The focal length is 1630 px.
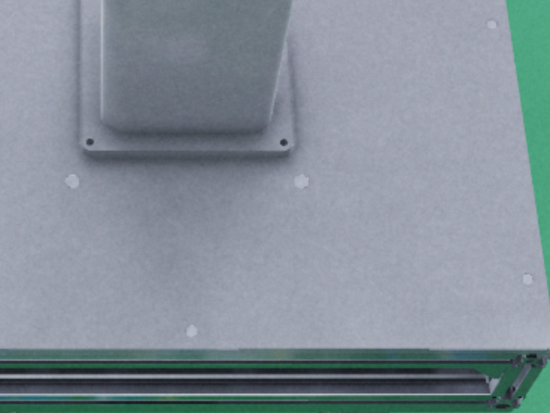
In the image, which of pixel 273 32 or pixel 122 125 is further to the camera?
pixel 122 125

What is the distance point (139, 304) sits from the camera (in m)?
1.28

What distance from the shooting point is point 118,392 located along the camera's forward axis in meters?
1.35

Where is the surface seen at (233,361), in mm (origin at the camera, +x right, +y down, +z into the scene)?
(-33, 122, 1294)

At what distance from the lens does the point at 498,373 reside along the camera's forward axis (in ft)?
4.40

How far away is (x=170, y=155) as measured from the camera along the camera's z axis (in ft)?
4.39

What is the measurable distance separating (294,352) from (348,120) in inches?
8.41

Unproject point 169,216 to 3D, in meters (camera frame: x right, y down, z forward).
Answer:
(-0.085, 0.008, 1.314)

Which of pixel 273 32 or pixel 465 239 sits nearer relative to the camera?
pixel 273 32

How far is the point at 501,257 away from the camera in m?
1.33

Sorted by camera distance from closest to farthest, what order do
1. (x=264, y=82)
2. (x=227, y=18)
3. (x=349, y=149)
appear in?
(x=227, y=18) < (x=264, y=82) < (x=349, y=149)

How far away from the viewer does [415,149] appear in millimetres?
1366

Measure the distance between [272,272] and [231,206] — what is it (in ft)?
0.21

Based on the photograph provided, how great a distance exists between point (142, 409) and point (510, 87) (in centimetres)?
41.3

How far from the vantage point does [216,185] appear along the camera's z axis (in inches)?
52.45

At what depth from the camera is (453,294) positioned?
51.50 inches

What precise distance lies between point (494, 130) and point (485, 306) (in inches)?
6.38

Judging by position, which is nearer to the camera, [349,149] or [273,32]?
[273,32]

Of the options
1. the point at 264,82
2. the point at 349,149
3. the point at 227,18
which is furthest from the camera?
the point at 349,149

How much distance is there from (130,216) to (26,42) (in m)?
0.19

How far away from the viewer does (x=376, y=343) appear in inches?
50.46

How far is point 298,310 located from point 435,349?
0.359ft

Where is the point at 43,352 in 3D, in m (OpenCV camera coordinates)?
(-0.179, 0.113, 1.257)
